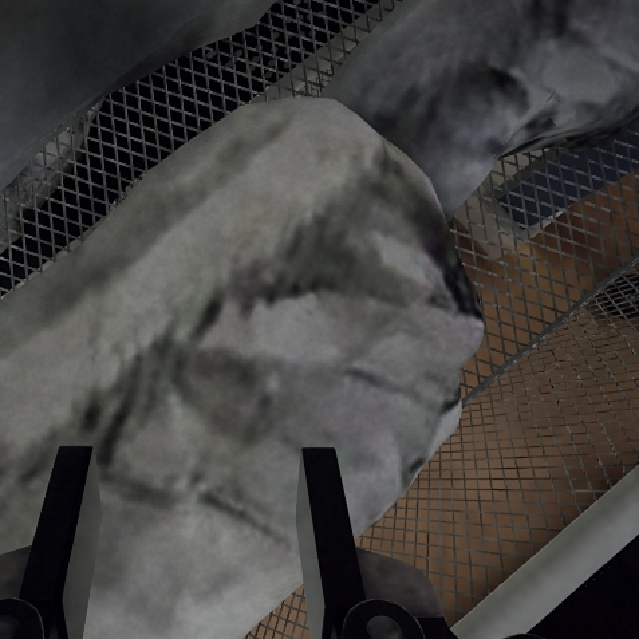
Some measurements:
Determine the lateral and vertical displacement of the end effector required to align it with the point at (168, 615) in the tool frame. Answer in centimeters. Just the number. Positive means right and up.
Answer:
[-1.0, -7.3]
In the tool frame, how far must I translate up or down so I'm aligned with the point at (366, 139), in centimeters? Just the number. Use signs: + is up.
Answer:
3.7
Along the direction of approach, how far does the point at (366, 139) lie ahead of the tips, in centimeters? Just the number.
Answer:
10.9
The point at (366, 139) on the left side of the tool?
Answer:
nope
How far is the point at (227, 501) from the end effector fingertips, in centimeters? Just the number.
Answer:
5.9
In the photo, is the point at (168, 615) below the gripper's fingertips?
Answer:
yep
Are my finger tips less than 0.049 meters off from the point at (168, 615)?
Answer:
nope
